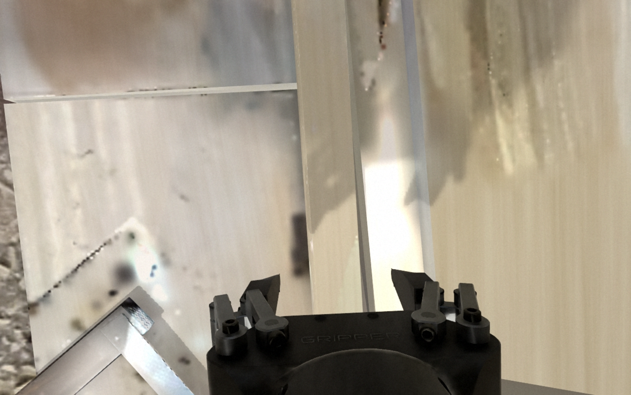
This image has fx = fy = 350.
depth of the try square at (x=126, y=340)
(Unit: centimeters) Close to 25.0 cm.
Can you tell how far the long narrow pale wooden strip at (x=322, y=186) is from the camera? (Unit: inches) Depth: 9.9 in.
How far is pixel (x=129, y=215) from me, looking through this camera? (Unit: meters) I'd say 0.262 m.
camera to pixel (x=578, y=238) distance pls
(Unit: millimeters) Approximately 301 mm.
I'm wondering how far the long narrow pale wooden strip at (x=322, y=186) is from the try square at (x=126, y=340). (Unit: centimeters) About 18.0 cm, straight-line.
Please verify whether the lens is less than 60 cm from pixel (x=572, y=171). Yes.
